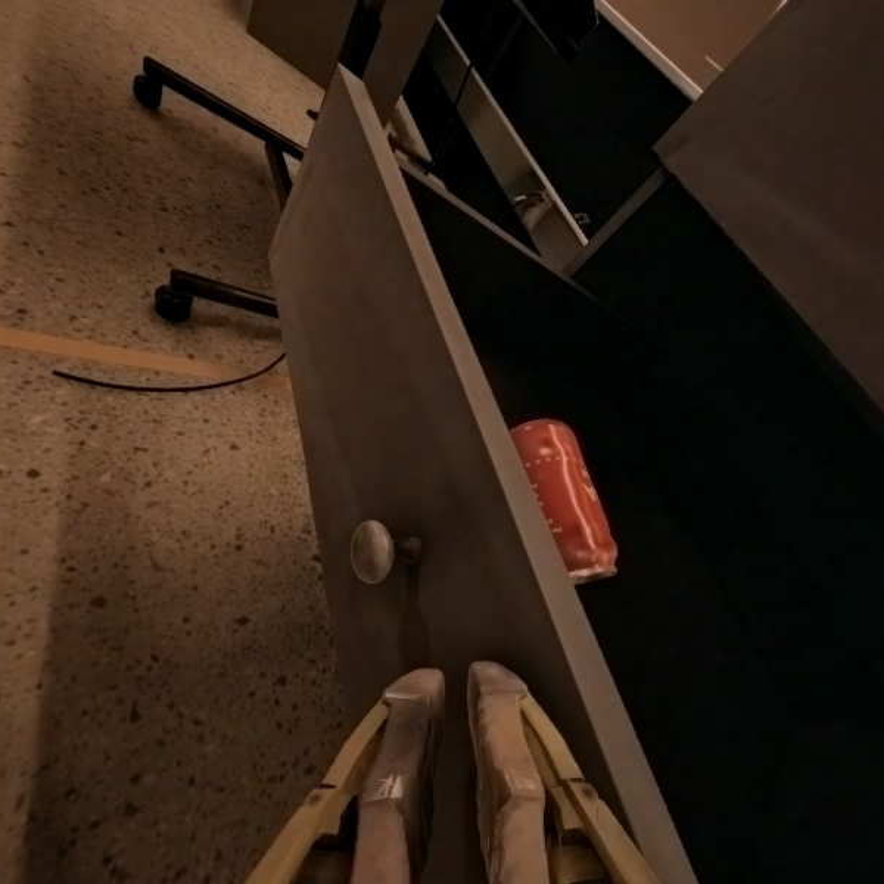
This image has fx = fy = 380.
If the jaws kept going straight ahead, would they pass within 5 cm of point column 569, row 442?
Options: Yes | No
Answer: No
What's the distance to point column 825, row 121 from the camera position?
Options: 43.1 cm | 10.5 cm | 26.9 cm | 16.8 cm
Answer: 26.9 cm
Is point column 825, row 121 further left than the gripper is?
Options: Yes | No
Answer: No
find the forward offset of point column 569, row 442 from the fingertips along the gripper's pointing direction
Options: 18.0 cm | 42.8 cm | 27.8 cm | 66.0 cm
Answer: 18.0 cm
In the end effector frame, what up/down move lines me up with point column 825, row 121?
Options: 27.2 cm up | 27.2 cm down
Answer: 27.2 cm up
